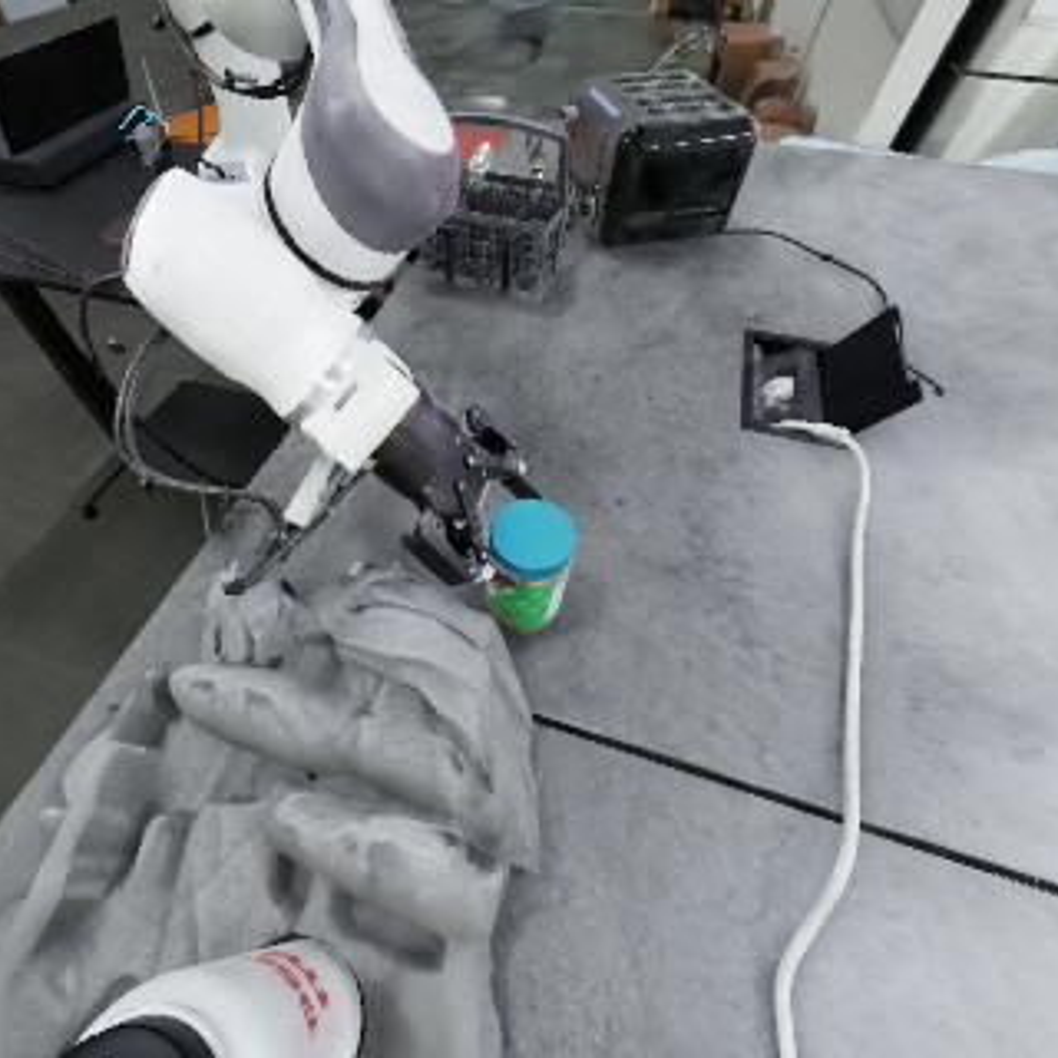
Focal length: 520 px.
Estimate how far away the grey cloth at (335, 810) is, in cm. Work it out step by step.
Real size ≈ 38.2 cm
Edge pixels: (46, 810), (538, 810)
Apparent size = 538 - 46 = 492 px
Depth = focal length × real size / apparent size = 520 × 38.2 / 492 = 40.4 cm
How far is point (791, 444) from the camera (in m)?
0.661
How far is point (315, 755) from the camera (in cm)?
38.8
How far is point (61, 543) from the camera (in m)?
1.752
